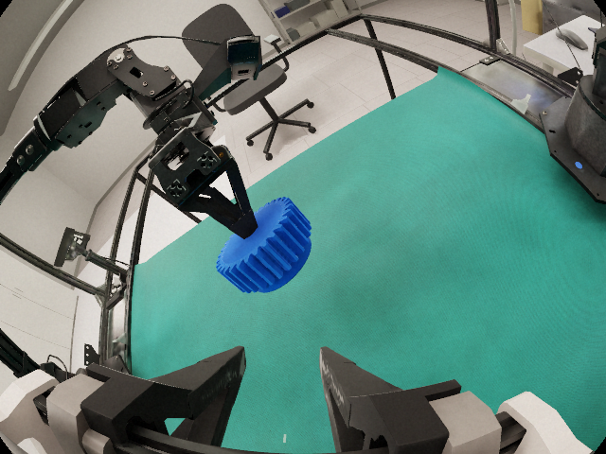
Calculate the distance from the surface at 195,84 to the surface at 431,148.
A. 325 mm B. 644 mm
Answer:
A
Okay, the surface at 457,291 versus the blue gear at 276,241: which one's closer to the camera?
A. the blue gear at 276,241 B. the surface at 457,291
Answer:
A
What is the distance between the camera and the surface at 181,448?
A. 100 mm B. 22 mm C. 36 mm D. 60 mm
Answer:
C
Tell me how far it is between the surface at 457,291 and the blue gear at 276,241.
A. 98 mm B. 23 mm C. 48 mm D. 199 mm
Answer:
D
